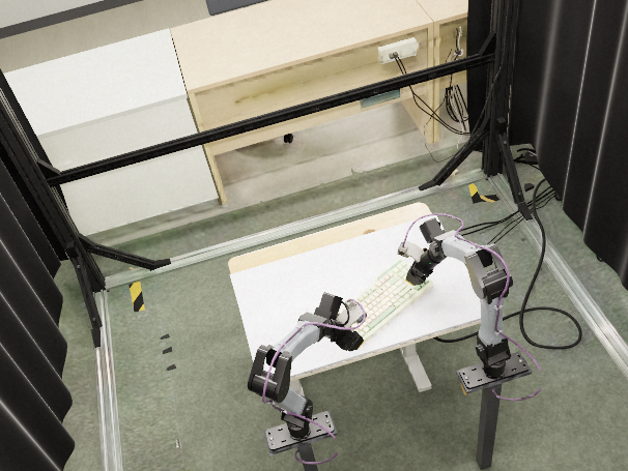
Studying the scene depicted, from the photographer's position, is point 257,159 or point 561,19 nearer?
point 561,19

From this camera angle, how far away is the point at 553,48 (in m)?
2.814

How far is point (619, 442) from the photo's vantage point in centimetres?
259.1

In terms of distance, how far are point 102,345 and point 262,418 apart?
884 millimetres

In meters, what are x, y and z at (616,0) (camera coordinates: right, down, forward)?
(1.004, -0.783, 2.365)

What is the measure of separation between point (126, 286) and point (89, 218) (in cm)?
42.6

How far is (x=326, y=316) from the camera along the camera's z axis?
198.1cm

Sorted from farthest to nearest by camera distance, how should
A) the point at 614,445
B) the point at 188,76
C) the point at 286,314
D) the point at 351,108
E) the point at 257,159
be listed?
the point at 257,159 > the point at 351,108 > the point at 188,76 > the point at 614,445 > the point at 286,314

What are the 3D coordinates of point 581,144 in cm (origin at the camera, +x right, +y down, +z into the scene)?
(107.3, -36.5, 283.2)

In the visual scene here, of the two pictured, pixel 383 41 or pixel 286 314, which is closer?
pixel 286 314

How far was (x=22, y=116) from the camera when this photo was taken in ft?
9.183

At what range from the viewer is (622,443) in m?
2.587

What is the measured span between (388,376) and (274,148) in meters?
1.679

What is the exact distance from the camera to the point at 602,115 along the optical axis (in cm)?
267.4

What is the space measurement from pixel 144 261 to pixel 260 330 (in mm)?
1248

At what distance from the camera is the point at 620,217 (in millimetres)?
2766

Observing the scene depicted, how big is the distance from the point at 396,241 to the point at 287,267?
41.1cm

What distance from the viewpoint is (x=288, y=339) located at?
1.802 m

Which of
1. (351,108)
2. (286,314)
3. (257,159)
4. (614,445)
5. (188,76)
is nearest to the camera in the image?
(286,314)

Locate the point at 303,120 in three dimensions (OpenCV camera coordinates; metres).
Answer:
(-0.057, -0.587, 3.554)

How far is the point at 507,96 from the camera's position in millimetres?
3275

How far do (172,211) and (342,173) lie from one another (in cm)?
95.8

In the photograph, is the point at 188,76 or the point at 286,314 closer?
the point at 286,314
